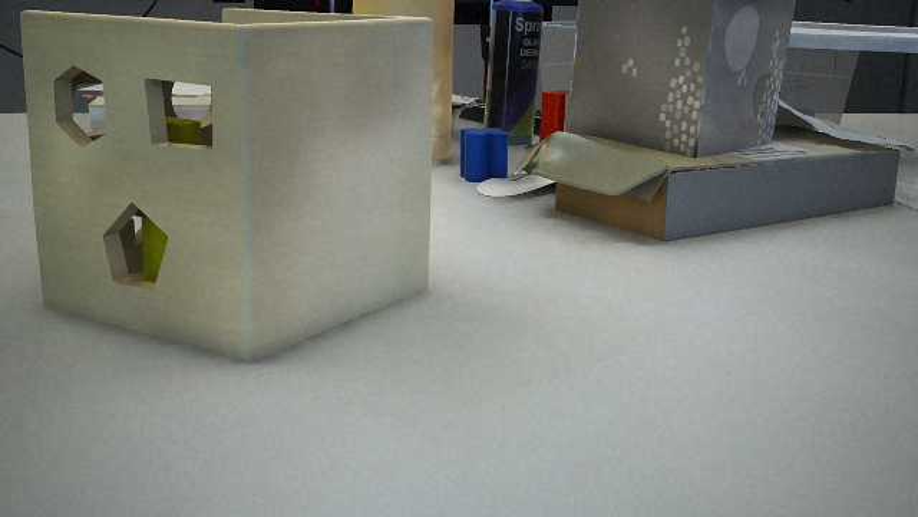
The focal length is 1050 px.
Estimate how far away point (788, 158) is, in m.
0.724
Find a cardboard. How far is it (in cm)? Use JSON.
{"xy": [809, 171], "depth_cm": 74.0}
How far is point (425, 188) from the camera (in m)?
0.544
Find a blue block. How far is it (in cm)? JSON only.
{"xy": [492, 160], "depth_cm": 86.3}
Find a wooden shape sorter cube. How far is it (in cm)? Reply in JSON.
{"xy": [303, 162], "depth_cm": 45.8}
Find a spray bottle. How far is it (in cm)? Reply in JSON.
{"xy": [507, 56], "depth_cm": 102.5}
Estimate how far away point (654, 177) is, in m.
0.669
